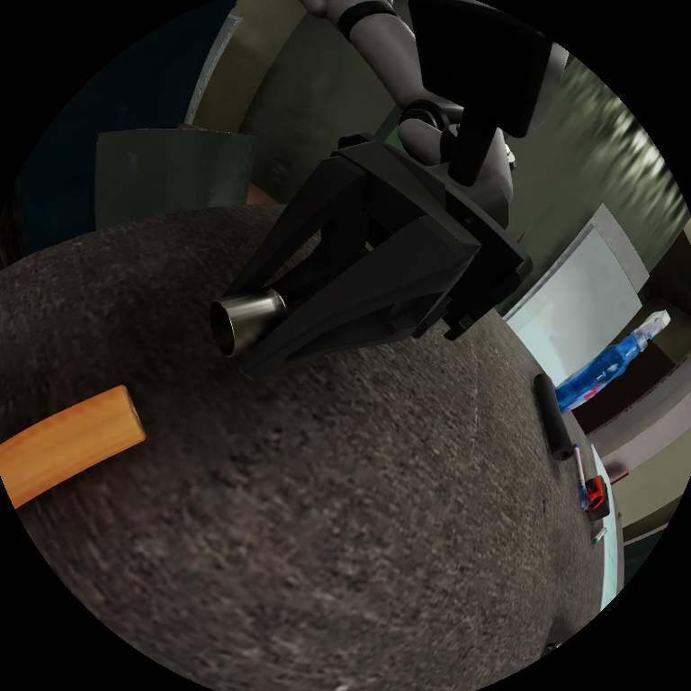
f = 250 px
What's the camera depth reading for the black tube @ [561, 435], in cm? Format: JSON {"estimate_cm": 21.4}
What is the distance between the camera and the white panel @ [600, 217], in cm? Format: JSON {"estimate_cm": 73.2}
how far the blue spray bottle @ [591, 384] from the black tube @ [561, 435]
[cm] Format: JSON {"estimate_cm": 12.1}
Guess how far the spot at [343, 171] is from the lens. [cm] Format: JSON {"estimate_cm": 7.7}
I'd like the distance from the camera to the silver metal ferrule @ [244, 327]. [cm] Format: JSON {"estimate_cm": 7.1}
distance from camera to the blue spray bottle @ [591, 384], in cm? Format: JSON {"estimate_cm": 24.8}
